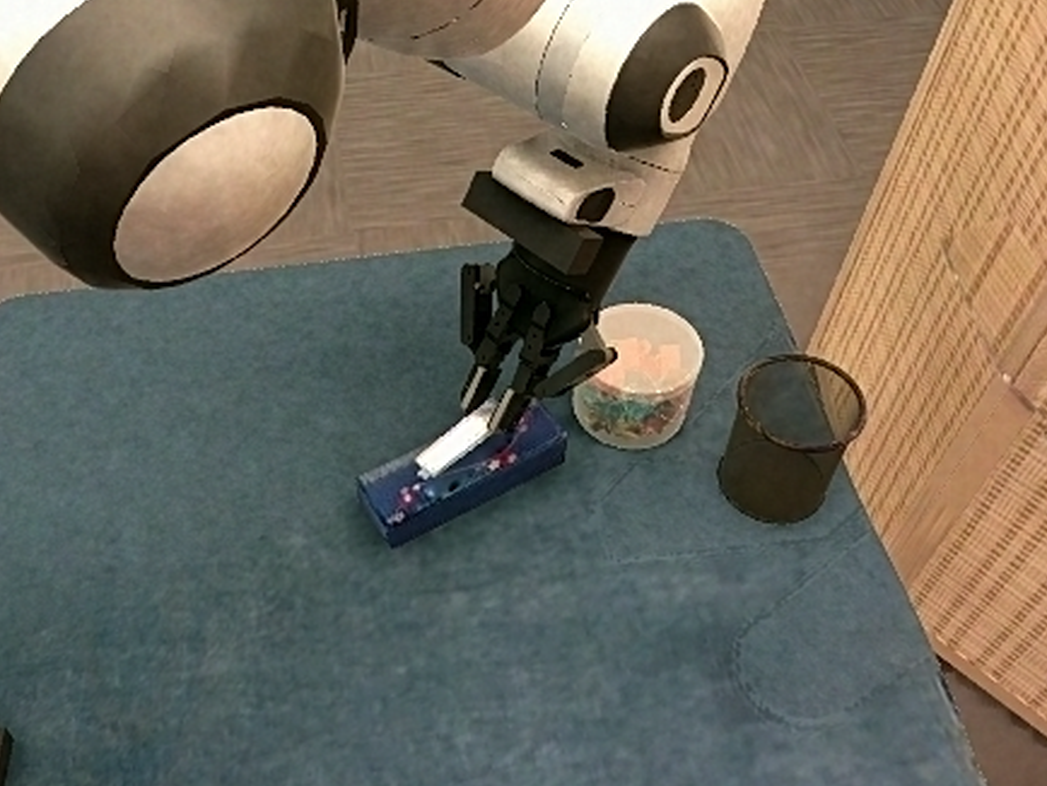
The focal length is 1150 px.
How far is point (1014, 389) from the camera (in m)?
1.233
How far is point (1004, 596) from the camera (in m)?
1.429
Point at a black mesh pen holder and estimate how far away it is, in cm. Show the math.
Position in the image: (778, 459)
Edges: (745, 515), (823, 359)
Size in pixels = sqrt((823 - 745)^2 + (515 - 359)^2) = 174 px
True size: about 13.0 cm
Depth = focal length * true size / size in pixels = 1150 * 13.0 / 174 = 85.9 cm
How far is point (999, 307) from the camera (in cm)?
127.3
